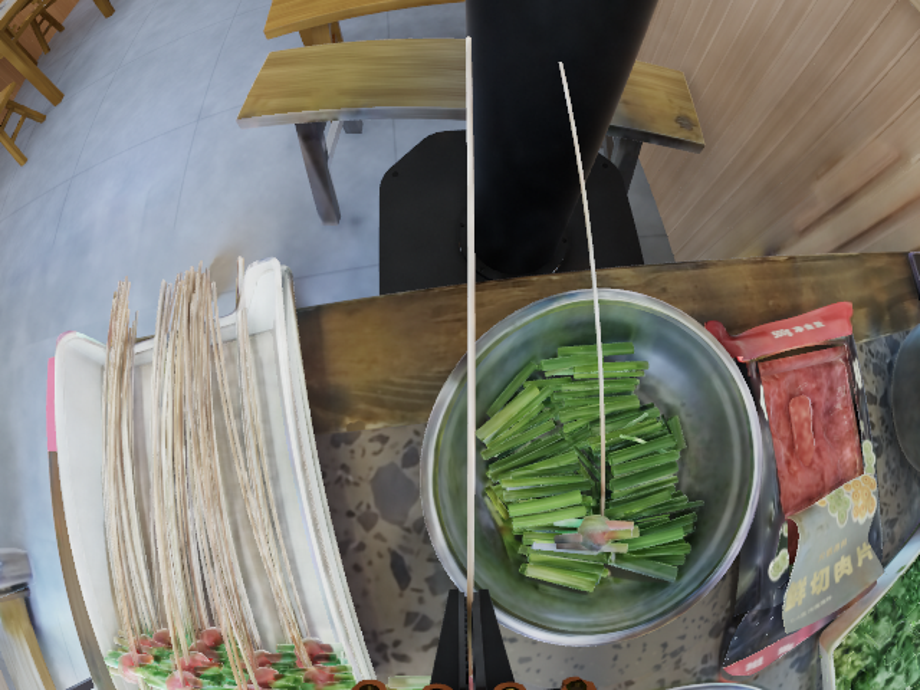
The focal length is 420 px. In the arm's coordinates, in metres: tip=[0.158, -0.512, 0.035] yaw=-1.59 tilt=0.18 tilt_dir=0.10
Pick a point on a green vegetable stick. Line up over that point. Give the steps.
Green vegetable stick: pixel (575, 496)
Spot straight below the gripper: (469, 568)
Error right in the image ≈ 0.069 m
Error up in the image ≈ 0.038 m
Image right, in the arm's axes = (cos(yaw), sin(yaw)) = (cos(-1.59), sin(-1.59)) = (-0.019, -1.000)
Image up, in the arm's axes = (-sin(yaw), cos(yaw)) = (1.000, -0.019)
Move = error right × image right + error up × image up = 0.069 × (-0.019, -1.000) + 0.038 × (1.000, -0.019) = (0.037, -0.070) m
New position = tip + move = (0.158, -0.512) + (0.037, -0.070) = (0.195, -0.582) m
Length of the move = √(0.037² + (-0.070)²) = 0.079 m
Lined up to begin with (within 0.02 m)? 0.079 ≥ 0.02, so no
